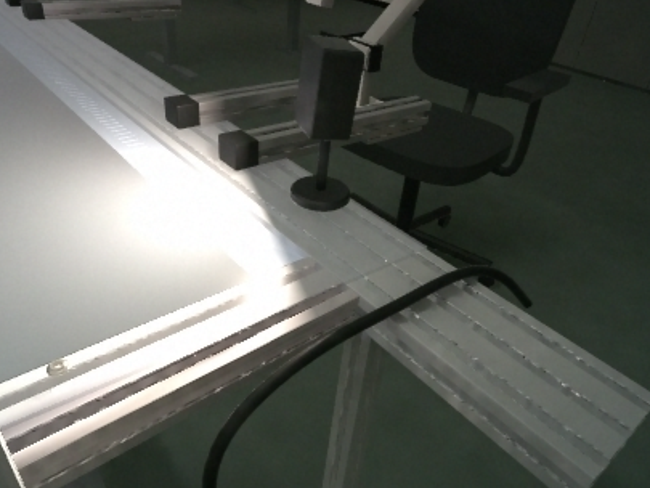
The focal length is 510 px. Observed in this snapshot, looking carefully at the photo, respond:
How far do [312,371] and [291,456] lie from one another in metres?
0.250

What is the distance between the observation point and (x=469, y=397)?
0.326 meters

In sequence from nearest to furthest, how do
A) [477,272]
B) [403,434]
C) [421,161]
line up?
[477,272] → [403,434] → [421,161]

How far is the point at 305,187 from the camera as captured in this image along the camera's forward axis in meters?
0.470

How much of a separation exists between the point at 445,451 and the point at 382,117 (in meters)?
0.855

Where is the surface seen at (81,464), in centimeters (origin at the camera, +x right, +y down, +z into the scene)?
(-12.7, 11.5, 26.7)

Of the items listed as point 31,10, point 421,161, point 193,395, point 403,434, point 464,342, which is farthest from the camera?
point 421,161

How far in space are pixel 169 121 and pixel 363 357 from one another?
13.86 inches

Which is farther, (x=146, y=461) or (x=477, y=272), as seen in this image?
(x=146, y=461)

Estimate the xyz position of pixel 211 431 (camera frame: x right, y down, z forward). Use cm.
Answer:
(-25.7, 42.3, 115.0)

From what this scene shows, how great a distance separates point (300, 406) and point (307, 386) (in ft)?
0.217

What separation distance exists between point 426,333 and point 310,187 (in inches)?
7.22

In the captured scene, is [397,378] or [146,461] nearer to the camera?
[146,461]

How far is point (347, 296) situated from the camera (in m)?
0.368

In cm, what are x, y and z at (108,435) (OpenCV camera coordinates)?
(-11.4, 10.1, 27.0)

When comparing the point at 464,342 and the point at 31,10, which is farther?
the point at 31,10

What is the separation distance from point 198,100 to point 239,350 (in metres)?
0.369

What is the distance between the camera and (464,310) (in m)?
0.366

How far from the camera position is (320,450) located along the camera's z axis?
44.60 inches

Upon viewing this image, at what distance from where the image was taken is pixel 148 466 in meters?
1.068

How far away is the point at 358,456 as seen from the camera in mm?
544

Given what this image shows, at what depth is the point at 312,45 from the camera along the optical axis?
0.396 m

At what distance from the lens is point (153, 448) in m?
1.102
